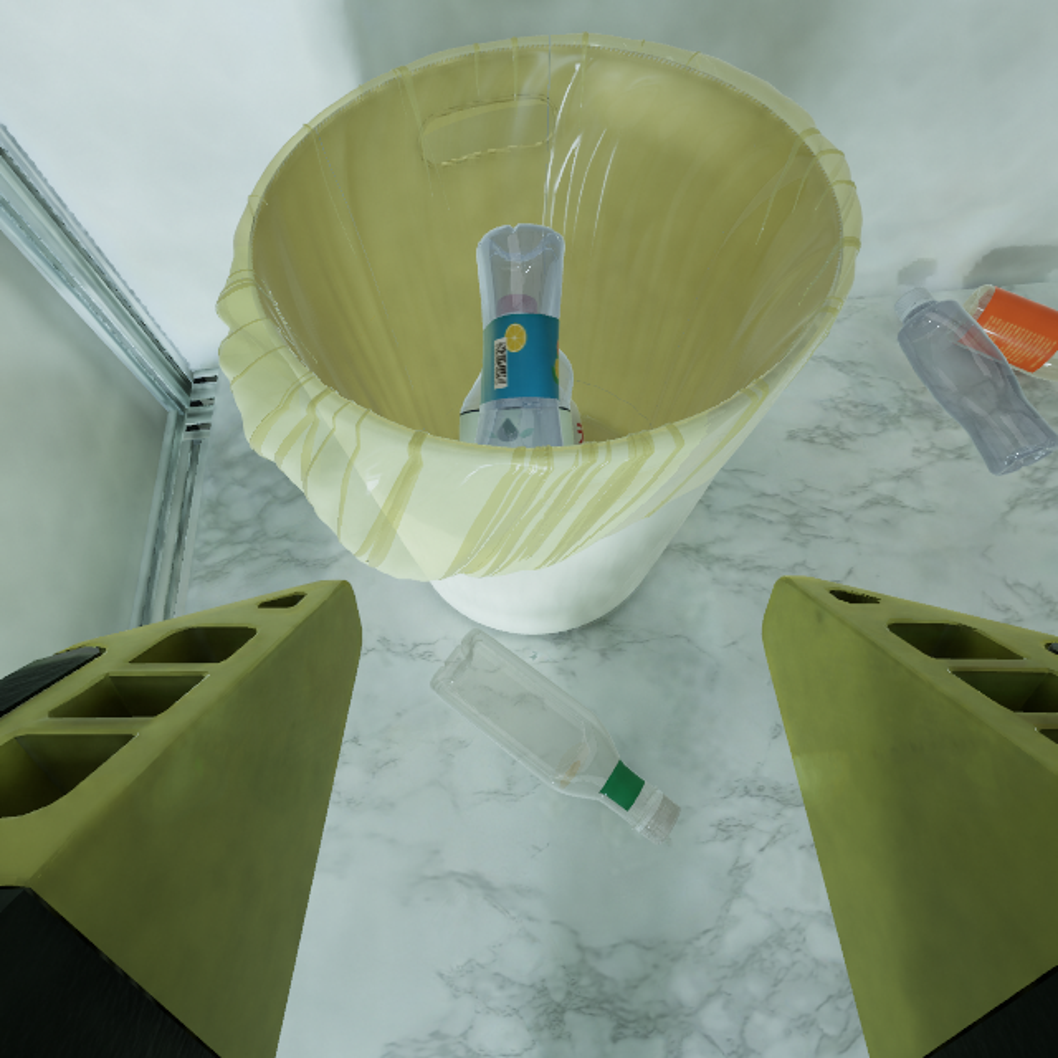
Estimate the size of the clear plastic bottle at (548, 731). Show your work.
Actual size ≈ 17.2 cm
Edge pixels: (450, 654), (654, 815)
Apparent size = √((654 − 450)² + (815 − 654)²) = 260 px
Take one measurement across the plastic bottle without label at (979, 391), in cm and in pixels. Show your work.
Actual size ≈ 18.3 cm
Edge pixels: (916, 304), (1032, 464)
Apparent size = √((1032 − 916)² + (464 − 304)²) = 198 px
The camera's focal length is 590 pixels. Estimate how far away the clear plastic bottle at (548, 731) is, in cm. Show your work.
Distance = focal length × actual size / apparent size = 590 × 17.2 / 260 = 39.0 cm
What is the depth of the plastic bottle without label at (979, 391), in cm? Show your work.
Distance = focal length × actual size / apparent size = 590 × 18.3 / 198 = 54.5 cm
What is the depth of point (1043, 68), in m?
0.445
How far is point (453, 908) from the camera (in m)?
0.401
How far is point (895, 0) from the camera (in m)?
0.395
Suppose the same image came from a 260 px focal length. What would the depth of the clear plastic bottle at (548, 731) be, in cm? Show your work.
Distance = focal length × actual size / apparent size = 260 × 17.2 / 260 = 17.2 cm
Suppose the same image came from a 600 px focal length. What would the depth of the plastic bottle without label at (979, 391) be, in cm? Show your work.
Distance = focal length × actual size / apparent size = 600 × 18.3 / 198 = 55.5 cm
